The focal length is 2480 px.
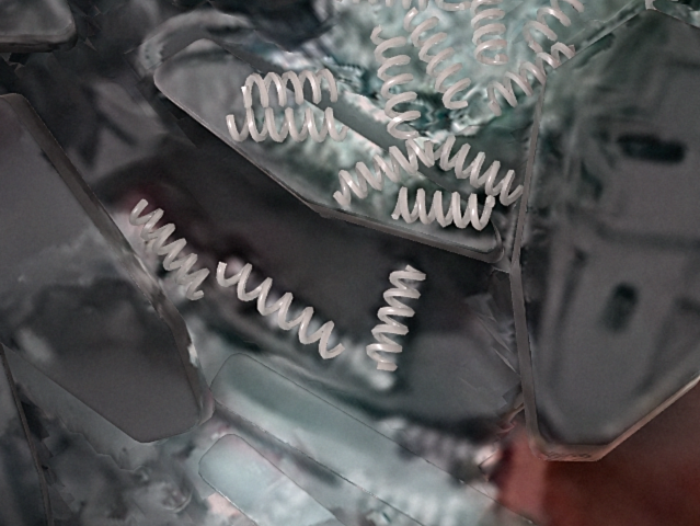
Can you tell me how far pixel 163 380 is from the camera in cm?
44.7

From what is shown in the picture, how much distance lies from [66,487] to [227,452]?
31 mm

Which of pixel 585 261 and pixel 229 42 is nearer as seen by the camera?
pixel 585 261

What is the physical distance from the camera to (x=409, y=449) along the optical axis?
1.521 ft

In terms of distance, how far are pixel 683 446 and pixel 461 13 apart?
0.091m

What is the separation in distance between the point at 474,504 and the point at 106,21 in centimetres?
11.9

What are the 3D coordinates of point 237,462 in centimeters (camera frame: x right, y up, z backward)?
(-2.1, -3.7, -46.2)

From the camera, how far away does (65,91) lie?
1.563 ft

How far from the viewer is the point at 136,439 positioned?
450mm

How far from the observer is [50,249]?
1.471ft

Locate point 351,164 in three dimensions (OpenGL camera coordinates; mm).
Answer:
(0, 18, -458)

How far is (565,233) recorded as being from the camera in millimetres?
442

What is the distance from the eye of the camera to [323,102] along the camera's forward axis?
472 millimetres

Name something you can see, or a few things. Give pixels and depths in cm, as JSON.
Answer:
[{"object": "strip", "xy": [357, 447], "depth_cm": 46.4}, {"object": "dark angular plate", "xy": [15, 244], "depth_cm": 45.0}]

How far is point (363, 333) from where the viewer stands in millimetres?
464

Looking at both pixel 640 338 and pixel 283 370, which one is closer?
pixel 640 338
